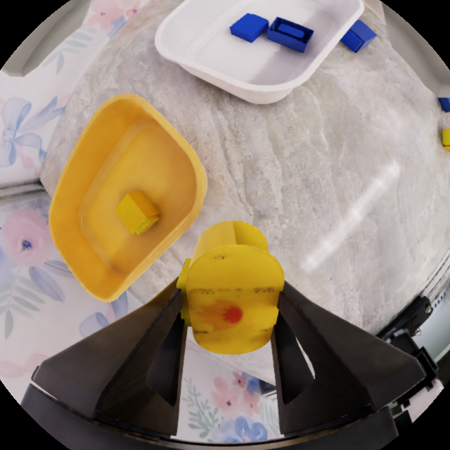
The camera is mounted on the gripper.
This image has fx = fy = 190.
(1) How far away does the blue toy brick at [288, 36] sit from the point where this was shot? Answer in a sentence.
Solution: The camera sees the blue toy brick at [288, 36] at a depth of 12.6 cm.
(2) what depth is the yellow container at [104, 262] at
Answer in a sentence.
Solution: Relative to the camera, the yellow container at [104, 262] sits at a depth of 25.7 cm.
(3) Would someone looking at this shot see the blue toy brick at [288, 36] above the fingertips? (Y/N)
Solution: Y.
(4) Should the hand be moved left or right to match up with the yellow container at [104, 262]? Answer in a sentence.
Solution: To bring the tool in line with the yellow container at [104, 262], nudge it left.
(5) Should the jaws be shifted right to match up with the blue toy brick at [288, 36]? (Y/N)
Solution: Y
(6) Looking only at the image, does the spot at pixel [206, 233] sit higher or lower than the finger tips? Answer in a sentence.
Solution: In the image, the spot at pixel [206, 233] appears higher than the finger tips.
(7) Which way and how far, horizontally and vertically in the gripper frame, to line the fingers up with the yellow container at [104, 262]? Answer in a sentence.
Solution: The sideways and vertical offset from the gripper's axis to the yellow container at [104, 262] is 19.7 cm to the left and 9.8 cm down.
